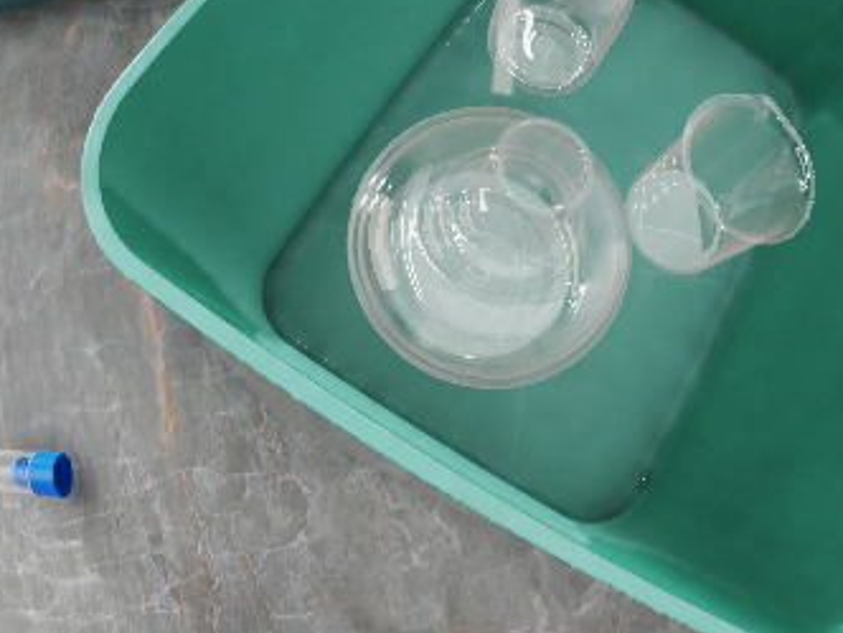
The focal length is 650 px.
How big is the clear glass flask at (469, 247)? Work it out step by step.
Actual size ~ 7.7 cm
Opposite edges: (347, 247), (631, 247)
Size in the image = 631 - 347 = 284 px
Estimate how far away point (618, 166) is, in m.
0.227
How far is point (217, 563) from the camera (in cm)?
18.8
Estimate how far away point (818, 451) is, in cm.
12.5
